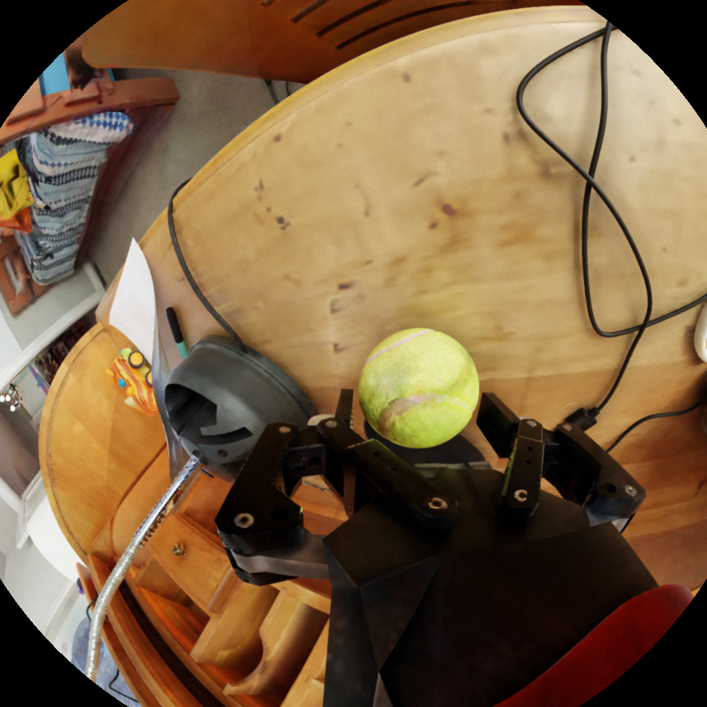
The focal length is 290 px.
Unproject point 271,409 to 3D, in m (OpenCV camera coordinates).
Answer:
(-0.064, 0.044, 0.217)

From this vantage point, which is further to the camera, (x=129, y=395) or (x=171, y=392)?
(x=129, y=395)

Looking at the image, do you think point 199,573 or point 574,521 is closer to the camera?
point 574,521

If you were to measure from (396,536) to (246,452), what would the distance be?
0.177m

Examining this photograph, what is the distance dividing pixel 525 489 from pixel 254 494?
0.078m

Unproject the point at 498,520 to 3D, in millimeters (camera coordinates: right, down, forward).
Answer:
(40, 46, 64)

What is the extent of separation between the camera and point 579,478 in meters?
0.086

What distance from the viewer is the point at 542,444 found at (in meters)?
0.087

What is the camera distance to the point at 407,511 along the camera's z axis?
67mm

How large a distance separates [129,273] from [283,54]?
0.970ft

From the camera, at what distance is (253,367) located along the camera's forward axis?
0.740ft

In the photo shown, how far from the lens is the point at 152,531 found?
159 mm

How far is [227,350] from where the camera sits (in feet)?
0.758

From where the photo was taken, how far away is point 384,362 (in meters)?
0.128

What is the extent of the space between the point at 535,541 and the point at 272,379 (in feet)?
0.709

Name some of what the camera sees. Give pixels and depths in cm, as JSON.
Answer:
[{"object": "power cord", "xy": [199, 295], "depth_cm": 19.7}, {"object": "black usb cable", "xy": [585, 416], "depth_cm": 13.8}, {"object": "dark grey lamp", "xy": [253, 397], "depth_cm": 21.1}, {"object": "orange toy car", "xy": [140, 382], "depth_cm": 35.6}, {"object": "green tennis ball", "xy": [419, 366], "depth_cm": 11.9}, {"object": "small drawer", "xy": [177, 538], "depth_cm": 32.7}]

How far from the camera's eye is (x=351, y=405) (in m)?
0.135

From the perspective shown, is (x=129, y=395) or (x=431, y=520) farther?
(x=129, y=395)
